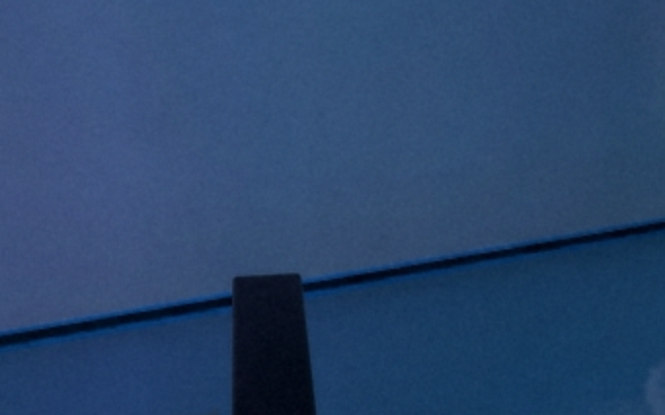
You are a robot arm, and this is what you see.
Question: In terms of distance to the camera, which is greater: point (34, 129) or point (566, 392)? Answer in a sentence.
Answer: Point (566, 392) is the farther one.

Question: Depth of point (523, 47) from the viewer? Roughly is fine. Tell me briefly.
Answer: Roughly 0.24 meters from the viewpoint.

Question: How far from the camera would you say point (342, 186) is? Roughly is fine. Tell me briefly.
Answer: 0.25 meters, roughly.

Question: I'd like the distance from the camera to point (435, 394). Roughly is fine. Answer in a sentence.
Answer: I'd say 0.27 meters.

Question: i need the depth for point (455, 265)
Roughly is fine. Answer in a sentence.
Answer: It's roughly 0.26 meters from the lens.

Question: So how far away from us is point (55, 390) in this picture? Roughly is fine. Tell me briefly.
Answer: 0.25 meters.

